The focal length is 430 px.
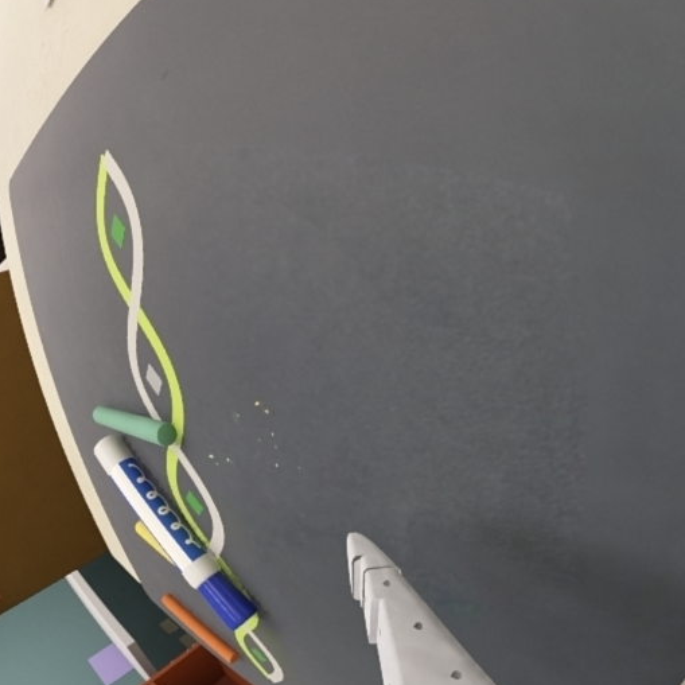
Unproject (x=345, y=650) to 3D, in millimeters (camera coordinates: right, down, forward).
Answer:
(3, 121, 141)

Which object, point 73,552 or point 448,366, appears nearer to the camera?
point 448,366

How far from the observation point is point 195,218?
4.43 inches

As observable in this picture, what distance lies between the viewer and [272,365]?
111 mm

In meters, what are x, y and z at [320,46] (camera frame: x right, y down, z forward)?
(-0.003, -0.060, 0.073)

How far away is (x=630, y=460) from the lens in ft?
0.205

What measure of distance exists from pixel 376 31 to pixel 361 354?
66 mm

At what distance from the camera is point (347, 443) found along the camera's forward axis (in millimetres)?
103

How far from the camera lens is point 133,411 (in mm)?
184

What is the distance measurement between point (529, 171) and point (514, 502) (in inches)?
2.45

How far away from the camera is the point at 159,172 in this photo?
0.117 m

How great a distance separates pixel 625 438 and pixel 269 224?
85 millimetres

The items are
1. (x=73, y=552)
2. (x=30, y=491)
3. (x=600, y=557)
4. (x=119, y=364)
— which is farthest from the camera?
(x=73, y=552)

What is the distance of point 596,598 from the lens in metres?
0.071

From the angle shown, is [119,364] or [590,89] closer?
[590,89]

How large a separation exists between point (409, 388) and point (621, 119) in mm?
63

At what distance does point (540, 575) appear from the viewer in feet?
0.261
